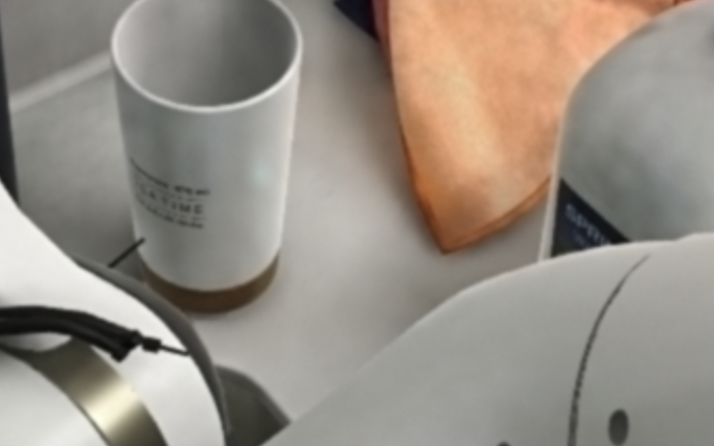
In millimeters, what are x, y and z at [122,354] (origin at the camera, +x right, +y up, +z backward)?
(-73, -41, -683)

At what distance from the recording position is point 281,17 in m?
1.050

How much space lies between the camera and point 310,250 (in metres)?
1.163

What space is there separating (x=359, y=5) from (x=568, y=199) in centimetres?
32.8

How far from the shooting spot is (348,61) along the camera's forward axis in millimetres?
1258

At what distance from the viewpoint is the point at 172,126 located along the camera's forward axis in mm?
1013

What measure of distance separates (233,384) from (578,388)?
0.632 meters

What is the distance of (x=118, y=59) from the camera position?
1.022 metres

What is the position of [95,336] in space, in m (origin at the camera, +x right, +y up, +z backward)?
(-0.081, -0.035, -0.680)

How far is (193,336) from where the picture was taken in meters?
0.734

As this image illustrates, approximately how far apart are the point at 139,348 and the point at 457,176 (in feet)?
1.583

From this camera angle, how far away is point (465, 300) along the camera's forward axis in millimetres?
575

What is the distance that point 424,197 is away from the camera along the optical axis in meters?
1.170
